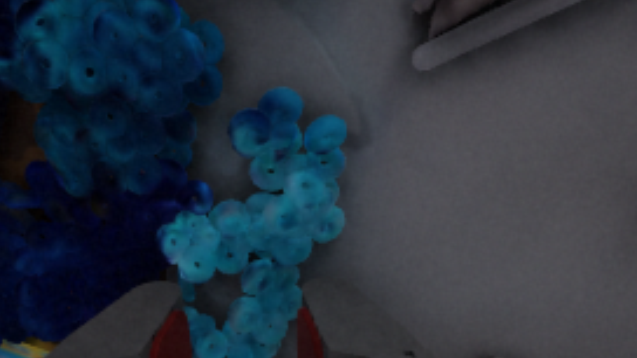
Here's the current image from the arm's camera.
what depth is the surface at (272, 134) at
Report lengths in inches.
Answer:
Around 6.1in.
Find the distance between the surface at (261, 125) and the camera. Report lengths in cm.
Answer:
The surface at (261, 125) sits about 14.9cm away.
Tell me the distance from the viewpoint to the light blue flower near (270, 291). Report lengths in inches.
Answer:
Approximately 7.2in.
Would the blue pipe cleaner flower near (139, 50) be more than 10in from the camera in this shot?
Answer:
No
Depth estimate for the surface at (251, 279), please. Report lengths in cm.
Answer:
Close to 17.3cm.
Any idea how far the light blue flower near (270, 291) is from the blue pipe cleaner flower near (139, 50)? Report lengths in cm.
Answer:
Around 9.5cm.
